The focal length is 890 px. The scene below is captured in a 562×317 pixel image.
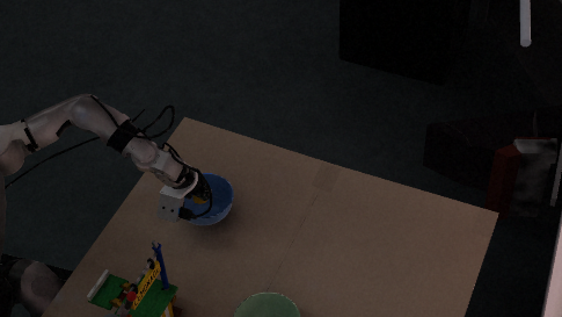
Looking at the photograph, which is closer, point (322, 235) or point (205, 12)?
point (322, 235)

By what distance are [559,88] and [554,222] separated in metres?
0.553

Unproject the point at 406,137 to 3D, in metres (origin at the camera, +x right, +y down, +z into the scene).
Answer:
(0.451, -0.075, 3.191)

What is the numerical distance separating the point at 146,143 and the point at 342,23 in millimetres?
1774

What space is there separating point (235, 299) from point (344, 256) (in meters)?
0.248

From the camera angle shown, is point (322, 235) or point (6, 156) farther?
point (322, 235)

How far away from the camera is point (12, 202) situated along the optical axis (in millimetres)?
3045

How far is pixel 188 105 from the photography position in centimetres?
335.3

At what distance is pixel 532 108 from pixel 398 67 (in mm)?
521

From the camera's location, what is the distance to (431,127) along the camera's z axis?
2.943 meters

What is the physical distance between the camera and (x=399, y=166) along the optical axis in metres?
3.094

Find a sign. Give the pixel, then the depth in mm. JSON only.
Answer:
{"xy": [154, 265], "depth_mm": 1630}

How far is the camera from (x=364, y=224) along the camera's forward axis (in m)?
1.922

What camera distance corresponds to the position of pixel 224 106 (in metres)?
3.342

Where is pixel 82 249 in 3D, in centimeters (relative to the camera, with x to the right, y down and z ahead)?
(-64.5, 29.4, 289.3)

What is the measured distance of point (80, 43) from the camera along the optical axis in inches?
143.08

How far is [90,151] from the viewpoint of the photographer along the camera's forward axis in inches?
126.05
